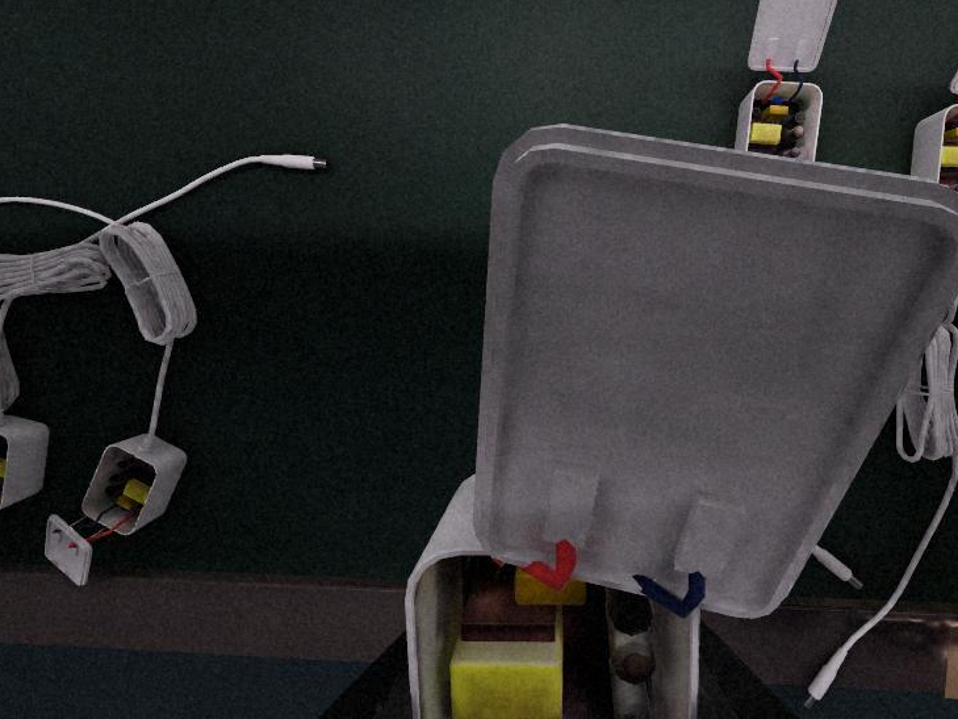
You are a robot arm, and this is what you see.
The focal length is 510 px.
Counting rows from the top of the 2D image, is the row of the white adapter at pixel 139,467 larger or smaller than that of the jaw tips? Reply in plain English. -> The row number is smaller for the white adapter at pixel 139,467.
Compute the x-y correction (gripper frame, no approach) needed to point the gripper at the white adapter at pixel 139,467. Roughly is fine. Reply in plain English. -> Go 26 centimeters to the left and 9 centimeters down.
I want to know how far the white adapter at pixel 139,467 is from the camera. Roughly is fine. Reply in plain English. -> 31 centimeters from the camera.
